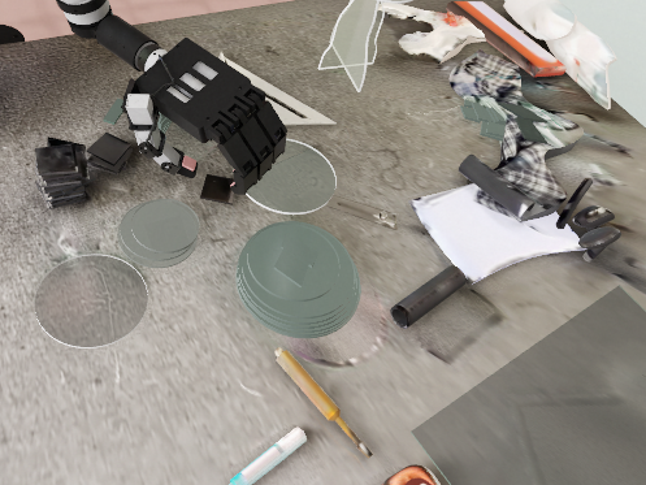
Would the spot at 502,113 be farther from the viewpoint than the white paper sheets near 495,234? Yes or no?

Yes.

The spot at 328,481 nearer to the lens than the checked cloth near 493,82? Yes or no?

Yes.

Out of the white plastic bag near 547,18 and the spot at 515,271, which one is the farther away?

The white plastic bag near 547,18.

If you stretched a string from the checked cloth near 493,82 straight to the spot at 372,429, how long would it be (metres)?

0.81 meters.

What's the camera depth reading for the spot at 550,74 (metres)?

1.44 meters.

